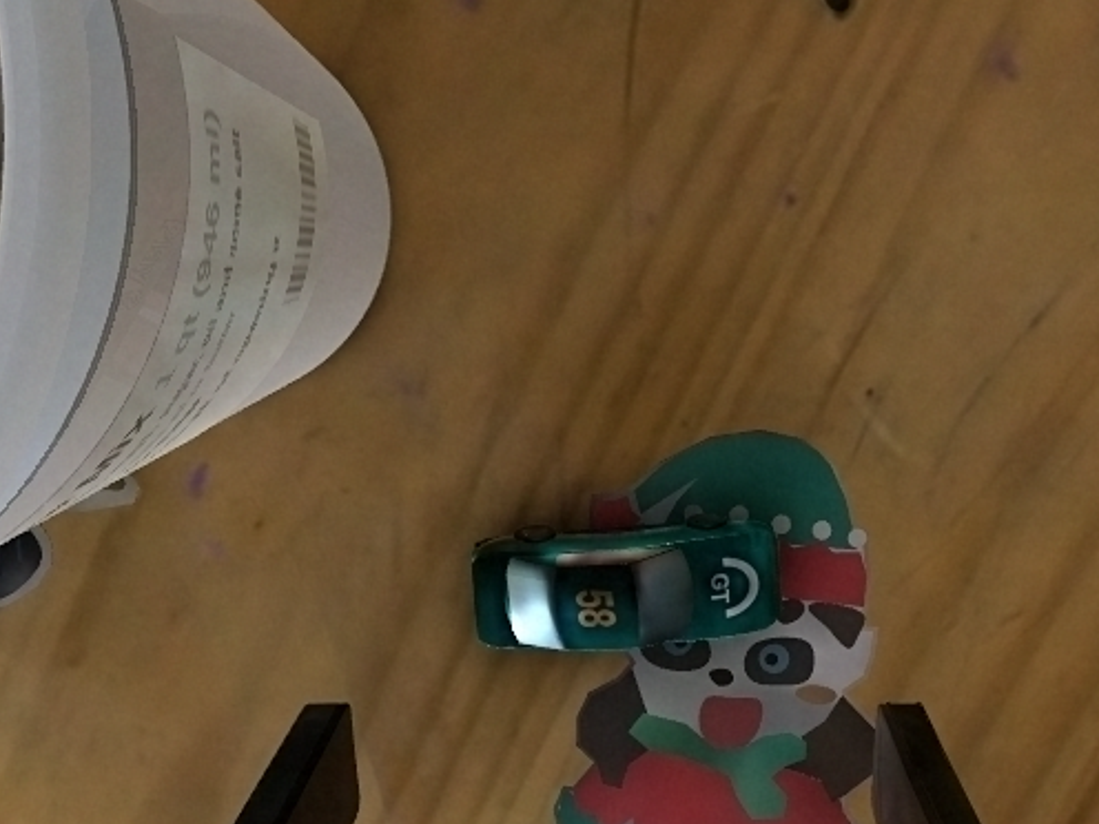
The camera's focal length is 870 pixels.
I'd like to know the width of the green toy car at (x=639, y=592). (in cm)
Roughly 2.7 centimetres
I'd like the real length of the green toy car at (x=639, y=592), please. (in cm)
Roughly 6.9 centimetres
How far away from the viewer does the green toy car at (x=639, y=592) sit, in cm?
Roughly 18.6 centimetres
